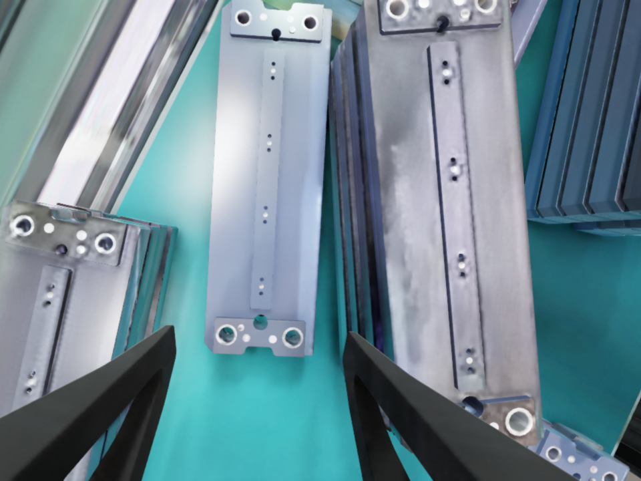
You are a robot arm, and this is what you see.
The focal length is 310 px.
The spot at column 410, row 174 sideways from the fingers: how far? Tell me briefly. Something like 0.054 metres to the right.
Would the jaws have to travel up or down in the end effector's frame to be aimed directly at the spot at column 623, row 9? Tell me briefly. Go up.
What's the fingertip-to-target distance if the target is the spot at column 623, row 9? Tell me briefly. The spot at column 623, row 9 is 0.217 metres away.
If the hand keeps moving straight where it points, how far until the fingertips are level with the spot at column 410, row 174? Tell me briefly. I'd say 0.021 metres.
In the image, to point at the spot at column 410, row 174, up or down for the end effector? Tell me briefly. The gripper should go up.
